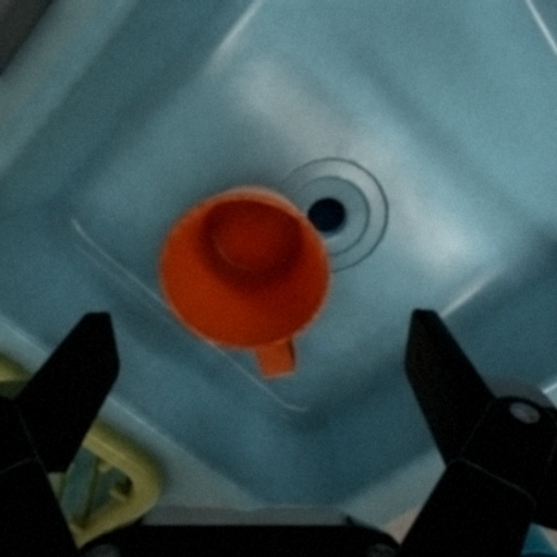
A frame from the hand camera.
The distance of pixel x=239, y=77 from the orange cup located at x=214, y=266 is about 7 centimeters.
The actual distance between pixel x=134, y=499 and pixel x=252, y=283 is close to 10 centimeters.
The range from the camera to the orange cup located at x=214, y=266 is 18 centimeters.
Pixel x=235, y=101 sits 16 centimeters from the camera.
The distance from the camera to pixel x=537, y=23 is 14 centimeters.
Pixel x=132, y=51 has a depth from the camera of 12 centimeters.
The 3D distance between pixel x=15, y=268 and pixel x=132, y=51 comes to 9 centimeters.
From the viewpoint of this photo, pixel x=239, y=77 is 15 centimeters away.
